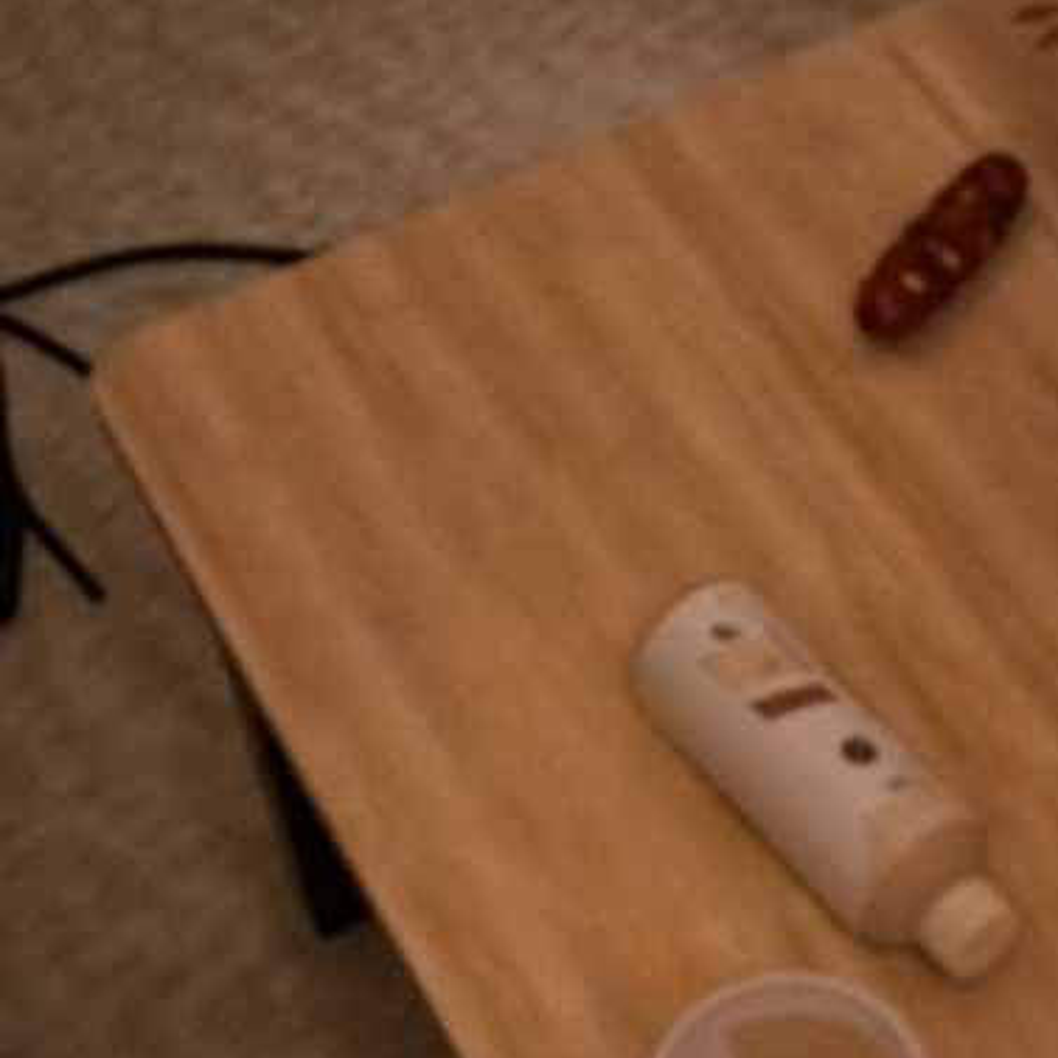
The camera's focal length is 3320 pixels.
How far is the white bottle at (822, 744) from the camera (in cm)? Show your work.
True size ≈ 6.6 cm
Endpoints: (750, 816), (864, 704)
Size in the image = √((864 - 750)² + (816 - 704)²) = 160 px
Depth = focal length × true size / size in the image = 3320 × 6.6 / 160 = 136.9 cm
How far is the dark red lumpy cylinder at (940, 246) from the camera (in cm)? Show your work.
True size ≈ 4.3 cm
Endpoints: (912, 217), (974, 280)
Size in the image = √((974 - 912)² + (280 - 217)²) = 88 px
Depth = focal length × true size / size in the image = 3320 × 4.3 / 88 = 162.2 cm
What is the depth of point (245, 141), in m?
2.322
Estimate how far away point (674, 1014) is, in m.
1.354
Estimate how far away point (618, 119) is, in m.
2.328
